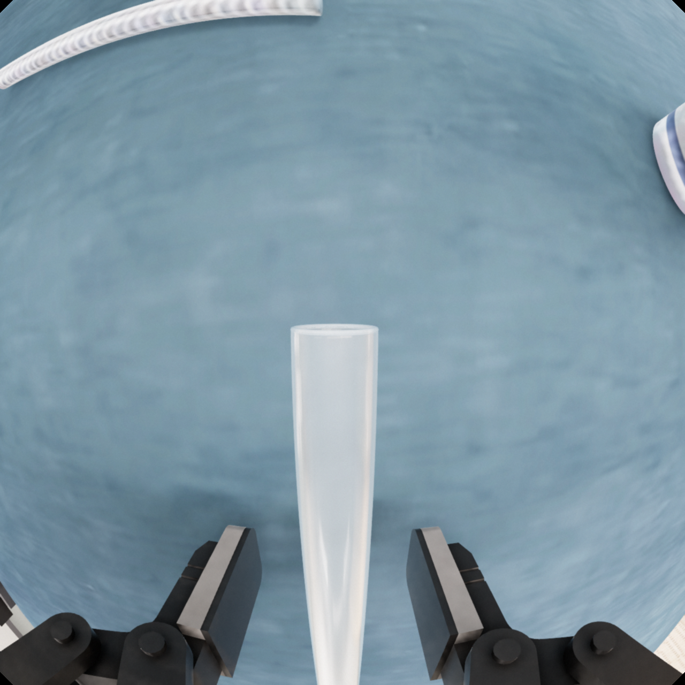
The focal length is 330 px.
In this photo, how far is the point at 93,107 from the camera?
7.9cm

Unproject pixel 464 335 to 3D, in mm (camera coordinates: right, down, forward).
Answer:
(35, -2, 90)

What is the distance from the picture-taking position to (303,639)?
107 millimetres

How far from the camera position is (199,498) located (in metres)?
0.10

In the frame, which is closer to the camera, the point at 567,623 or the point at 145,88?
the point at 145,88

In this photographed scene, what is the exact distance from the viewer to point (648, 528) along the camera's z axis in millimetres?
103

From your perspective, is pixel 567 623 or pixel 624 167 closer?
pixel 624 167

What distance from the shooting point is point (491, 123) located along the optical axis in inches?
3.21

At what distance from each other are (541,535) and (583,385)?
64mm

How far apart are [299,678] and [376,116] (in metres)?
0.26

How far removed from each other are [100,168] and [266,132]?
0.208 ft

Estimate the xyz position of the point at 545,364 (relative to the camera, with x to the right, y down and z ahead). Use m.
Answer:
(0.065, 0.007, 0.091)

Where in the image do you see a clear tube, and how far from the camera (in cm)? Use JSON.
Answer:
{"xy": [345, 531], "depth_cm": 7.5}

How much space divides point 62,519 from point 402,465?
16.2 centimetres

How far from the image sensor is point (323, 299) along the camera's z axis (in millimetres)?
89

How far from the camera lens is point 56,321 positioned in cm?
8.9

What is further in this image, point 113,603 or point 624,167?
point 113,603

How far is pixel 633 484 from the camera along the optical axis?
3.87 inches
